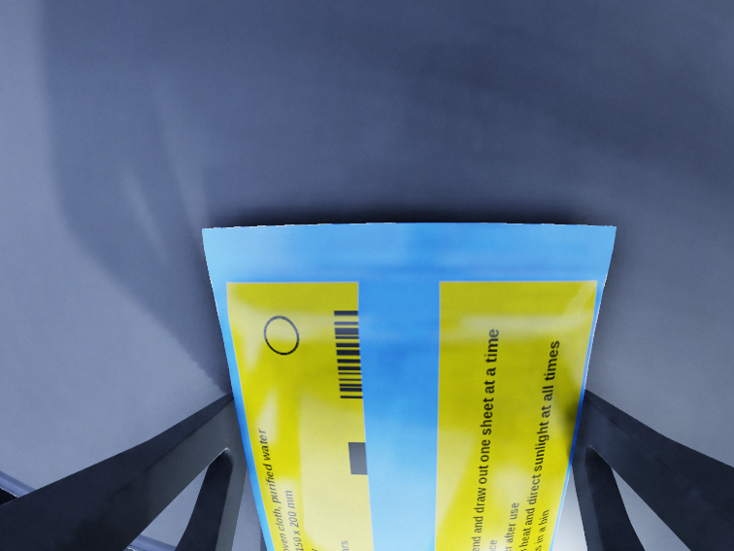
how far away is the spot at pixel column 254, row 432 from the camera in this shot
Approximately 10.4cm
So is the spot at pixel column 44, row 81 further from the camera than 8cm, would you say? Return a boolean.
True
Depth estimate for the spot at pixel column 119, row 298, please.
Approximately 11.6cm
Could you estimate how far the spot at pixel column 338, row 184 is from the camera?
Approximately 10.4cm
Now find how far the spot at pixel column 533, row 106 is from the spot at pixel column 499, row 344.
Approximately 5.3cm
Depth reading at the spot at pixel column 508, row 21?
Approximately 9.2cm
